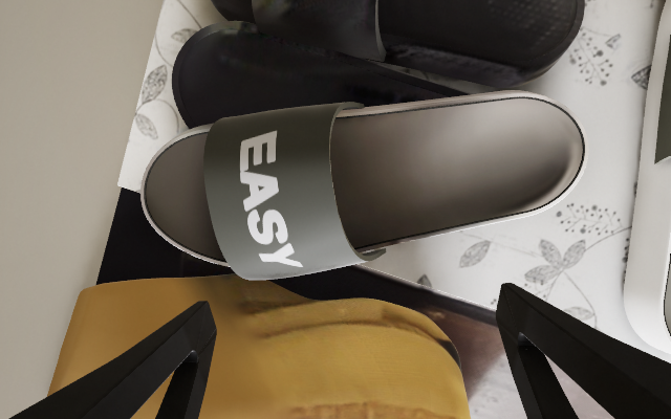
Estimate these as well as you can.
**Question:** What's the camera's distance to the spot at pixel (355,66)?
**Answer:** roughly 25.6 cm

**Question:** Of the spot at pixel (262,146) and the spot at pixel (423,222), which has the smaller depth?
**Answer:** the spot at pixel (262,146)

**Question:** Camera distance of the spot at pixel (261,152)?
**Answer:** roughly 19.6 cm

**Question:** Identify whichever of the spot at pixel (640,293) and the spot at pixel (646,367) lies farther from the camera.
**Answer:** the spot at pixel (640,293)

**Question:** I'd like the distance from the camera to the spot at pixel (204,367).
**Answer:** roughly 11.0 cm

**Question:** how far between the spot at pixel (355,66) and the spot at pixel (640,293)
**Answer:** roughly 26.0 cm

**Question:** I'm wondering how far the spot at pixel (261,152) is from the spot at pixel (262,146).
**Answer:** roughly 0.4 cm

